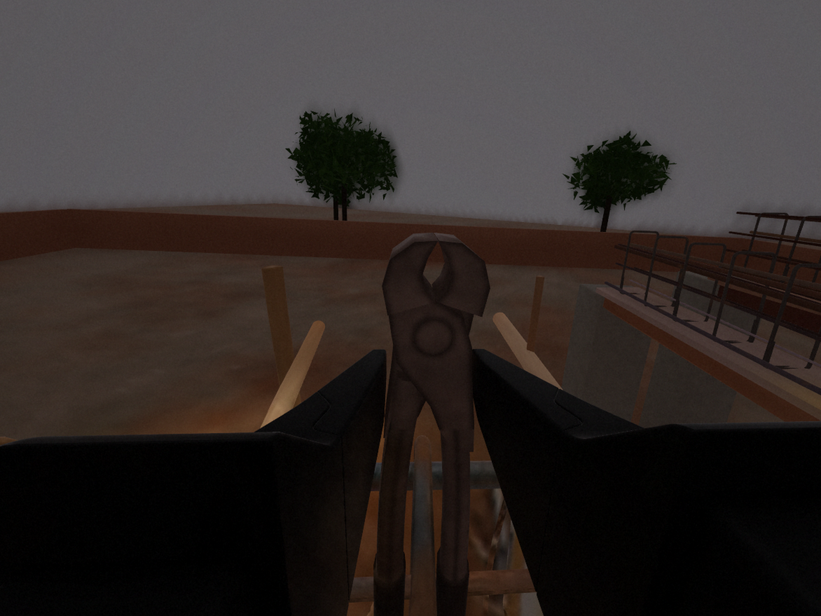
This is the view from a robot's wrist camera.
Input: find the forward offset of the spot at pixel (508, 577) from the fingertips along the gripper's axis
Roughly is fine. Tell me briefly.
Output: Around 3 cm to go.
Input: Exercise: find the lateral displacement from the fingertips to the spot at pixel (508, 577). Roughly is fine. Tell me briefly.
Output: 5 cm to the right, roughly.
Input: Where does the spot at pixel (418, 478) sit relative to the end effector, in its frame, along all three axes? Roughly is fine. Answer in a sentence.
Output: It's 0 cm to the left, 6 cm down and 1 cm forward.
